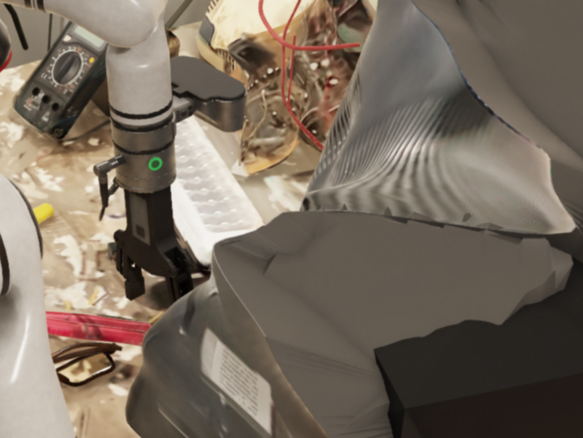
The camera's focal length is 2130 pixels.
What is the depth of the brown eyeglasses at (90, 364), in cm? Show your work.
Physical span: about 3.9 cm
Edge pixels: (83, 342), (95, 379)
Span in the image = sqrt((95 - 83)^2 + (379 - 342)^2) = 39 px
Distance = focal length * physical span / span in the image = 2130 * 3.9 / 39 = 213.0 cm
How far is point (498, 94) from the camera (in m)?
1.70
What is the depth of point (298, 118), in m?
2.32
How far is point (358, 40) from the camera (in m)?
2.25
